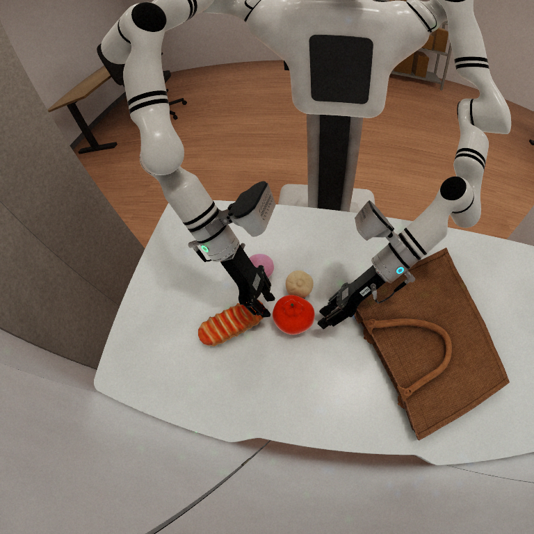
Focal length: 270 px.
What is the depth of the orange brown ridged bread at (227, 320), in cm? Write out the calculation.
Actual span: about 6.0 cm
Opposite edges: (222, 310), (235, 336)
Span in the image = sqrt((235 - 222)^2 + (336 - 310)^2) = 29 px
Depth = focal length * actual span / span in the image = 270 * 6.0 / 29 = 55.9 cm
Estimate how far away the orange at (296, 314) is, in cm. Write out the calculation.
Actual span: about 8.3 cm
Opposite edges: (272, 314), (314, 314)
Span in the image = 314 - 272 = 42 px
Depth = focal length * actual span / span in the image = 270 * 8.3 / 42 = 53.4 cm
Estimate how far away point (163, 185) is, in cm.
37.9
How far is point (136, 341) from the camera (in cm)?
58.6
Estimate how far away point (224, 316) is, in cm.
56.3
